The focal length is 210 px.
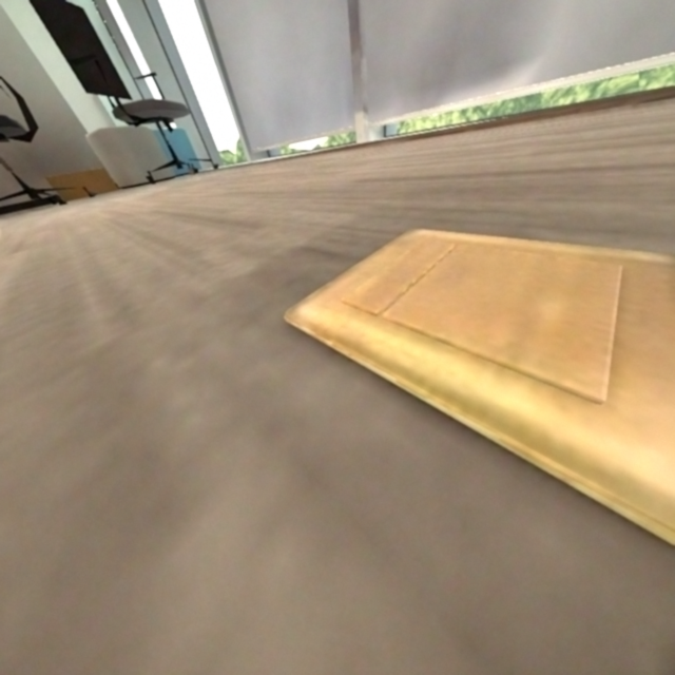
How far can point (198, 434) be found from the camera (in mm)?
64

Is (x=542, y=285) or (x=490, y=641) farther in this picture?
(x=542, y=285)

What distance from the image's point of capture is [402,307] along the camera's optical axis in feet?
0.28

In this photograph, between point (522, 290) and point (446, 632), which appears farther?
point (522, 290)

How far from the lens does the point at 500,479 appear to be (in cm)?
4.6

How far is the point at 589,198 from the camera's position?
153 mm

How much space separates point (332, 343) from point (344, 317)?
15mm

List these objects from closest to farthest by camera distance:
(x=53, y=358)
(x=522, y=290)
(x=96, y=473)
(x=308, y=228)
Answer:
1. (x=96, y=473)
2. (x=522, y=290)
3. (x=53, y=358)
4. (x=308, y=228)

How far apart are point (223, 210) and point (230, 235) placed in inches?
6.79

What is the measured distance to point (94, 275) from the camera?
0.634ft

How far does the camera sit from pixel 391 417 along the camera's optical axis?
0.194 ft

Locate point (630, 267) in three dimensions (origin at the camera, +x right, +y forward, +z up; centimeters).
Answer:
(11.7, 8.6, 2.8)

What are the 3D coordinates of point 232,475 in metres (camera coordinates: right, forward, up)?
(-0.027, 0.054, -0.035)

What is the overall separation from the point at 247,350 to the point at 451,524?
8.1 cm

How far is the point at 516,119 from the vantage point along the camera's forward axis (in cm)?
73.6

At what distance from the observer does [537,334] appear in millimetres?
66
